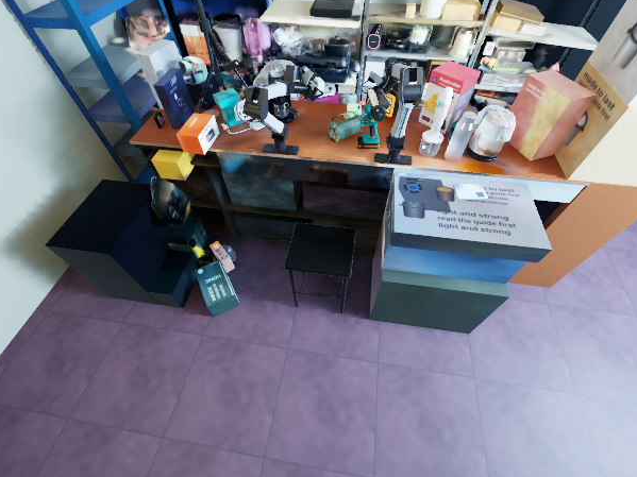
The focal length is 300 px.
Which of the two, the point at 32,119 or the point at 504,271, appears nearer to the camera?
the point at 504,271

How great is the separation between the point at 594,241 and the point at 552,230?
0.28 metres

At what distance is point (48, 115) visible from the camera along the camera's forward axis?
2.13 m

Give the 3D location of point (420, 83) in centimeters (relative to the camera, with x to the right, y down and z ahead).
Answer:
(43.1, -65.9, 127.3)

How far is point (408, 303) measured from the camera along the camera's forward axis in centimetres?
182.6

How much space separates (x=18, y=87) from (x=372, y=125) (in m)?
2.28

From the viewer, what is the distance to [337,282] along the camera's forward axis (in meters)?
2.30

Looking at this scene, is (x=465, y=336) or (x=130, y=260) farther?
(x=465, y=336)

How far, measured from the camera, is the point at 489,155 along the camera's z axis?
5.143ft

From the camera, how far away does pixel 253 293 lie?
2.25 m

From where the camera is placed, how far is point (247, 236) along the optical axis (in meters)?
2.49

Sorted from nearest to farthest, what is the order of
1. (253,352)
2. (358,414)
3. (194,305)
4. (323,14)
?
(358,414) → (253,352) → (194,305) → (323,14)

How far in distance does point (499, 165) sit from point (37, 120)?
297.0cm

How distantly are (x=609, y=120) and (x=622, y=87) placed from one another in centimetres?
12.7

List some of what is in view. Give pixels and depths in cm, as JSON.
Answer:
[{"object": "flat stove carton", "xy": [437, 223], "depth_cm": 139.7}, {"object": "dark green carton", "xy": [438, 294], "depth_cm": 169.1}, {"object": "stool", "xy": [312, 256], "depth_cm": 175.8}, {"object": "navy lamp carton", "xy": [174, 100], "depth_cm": 171.9}, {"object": "yellow carton", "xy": [178, 162], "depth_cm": 171.8}]

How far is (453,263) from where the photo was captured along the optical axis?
5.168 ft

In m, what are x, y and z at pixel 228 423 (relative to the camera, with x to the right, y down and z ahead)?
(-0.532, 1.084, 1.734)

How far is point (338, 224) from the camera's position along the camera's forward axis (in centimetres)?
220.3
